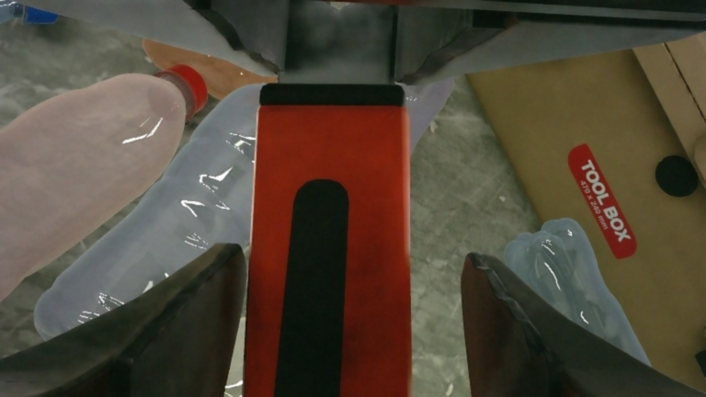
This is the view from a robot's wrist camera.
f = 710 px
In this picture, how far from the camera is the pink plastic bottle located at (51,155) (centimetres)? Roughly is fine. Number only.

29

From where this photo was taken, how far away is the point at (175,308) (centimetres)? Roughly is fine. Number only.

11

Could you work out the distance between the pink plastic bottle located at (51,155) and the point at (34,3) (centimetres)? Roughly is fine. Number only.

23

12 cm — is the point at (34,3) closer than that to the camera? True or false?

true

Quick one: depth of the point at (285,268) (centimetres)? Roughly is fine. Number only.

13

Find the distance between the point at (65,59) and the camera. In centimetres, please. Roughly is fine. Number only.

40

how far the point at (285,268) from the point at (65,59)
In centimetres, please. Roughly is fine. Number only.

32

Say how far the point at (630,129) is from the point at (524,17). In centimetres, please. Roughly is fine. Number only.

41

